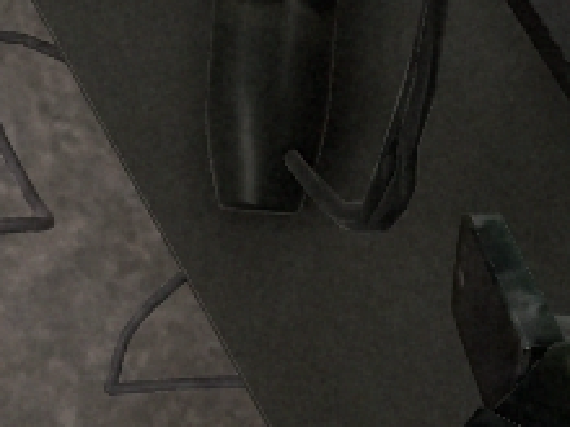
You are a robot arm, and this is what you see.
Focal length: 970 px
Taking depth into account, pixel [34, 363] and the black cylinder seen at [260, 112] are 105.4 centimeters apart.
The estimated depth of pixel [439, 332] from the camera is 32.3 centimeters.
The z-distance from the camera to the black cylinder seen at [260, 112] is 28.4 centimeters.
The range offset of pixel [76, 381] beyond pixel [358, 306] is 94.3 centimeters.
